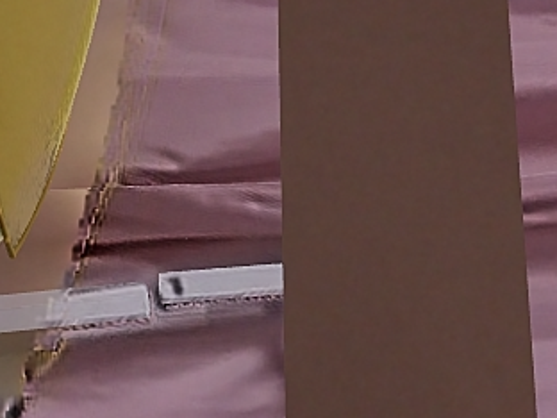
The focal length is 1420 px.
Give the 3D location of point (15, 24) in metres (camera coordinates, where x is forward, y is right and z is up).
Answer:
(0.840, -0.151, 0.106)

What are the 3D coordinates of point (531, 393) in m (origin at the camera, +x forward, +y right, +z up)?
(0.073, 0.013, -0.010)

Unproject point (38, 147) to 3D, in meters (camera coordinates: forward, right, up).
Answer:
(0.913, -0.151, 0.038)

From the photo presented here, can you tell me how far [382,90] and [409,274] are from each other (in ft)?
0.036

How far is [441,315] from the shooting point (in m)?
0.075

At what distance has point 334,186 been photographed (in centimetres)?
7.8

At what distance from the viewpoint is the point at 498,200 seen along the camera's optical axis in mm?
77

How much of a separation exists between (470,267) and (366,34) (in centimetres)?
1.5

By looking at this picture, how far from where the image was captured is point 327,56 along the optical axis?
3.17 inches

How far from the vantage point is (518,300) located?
0.245 feet

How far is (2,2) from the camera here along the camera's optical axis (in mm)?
824

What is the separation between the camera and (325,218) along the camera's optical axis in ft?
0.253

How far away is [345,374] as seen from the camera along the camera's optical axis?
7.4 centimetres

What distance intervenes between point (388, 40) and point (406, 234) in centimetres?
1.2

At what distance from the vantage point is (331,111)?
7.9 centimetres
